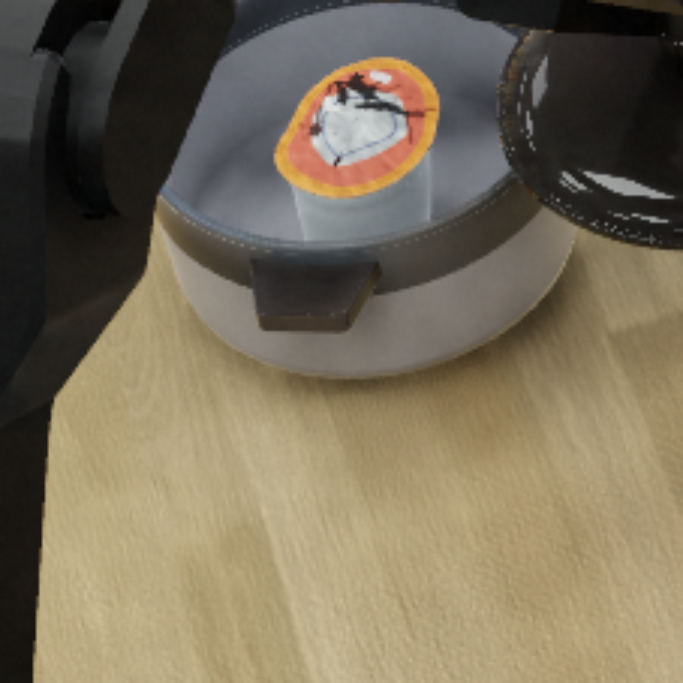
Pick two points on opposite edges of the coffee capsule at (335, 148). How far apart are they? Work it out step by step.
Real span ~ 4.4 cm
Edges: (276, 148), (430, 148)
Span in pixels = 430 - 276 = 154 px
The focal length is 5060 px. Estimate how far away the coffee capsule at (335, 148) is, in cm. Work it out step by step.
Distance = focal length * real span / span in pixels = 5060 * 4.4 / 154 = 144.6 cm
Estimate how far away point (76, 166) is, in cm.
90.3
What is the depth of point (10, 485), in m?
0.934
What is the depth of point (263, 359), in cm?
141.6
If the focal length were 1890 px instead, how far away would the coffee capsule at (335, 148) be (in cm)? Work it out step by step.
Distance = focal length * real span / span in pixels = 1890 * 4.4 / 154 = 54.0 cm
